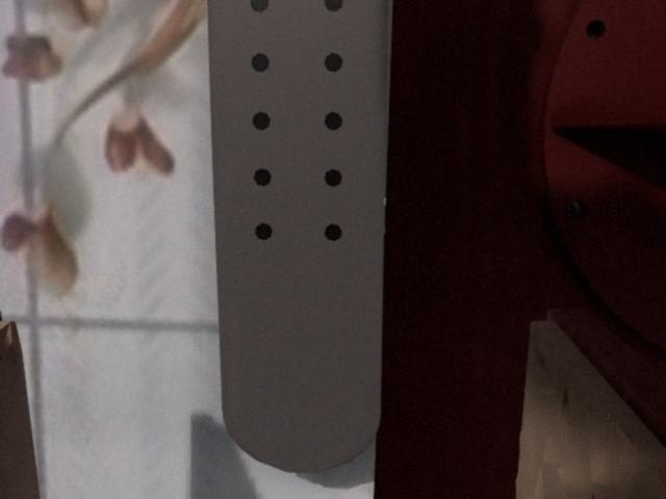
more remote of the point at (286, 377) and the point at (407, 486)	the point at (407, 486)
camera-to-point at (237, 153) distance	3.3 in
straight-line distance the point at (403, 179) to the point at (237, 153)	10.4 in
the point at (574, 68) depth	12.5 in
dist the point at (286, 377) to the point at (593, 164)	10.9 in
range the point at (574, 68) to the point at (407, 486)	9.2 in
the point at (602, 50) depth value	12.5 in
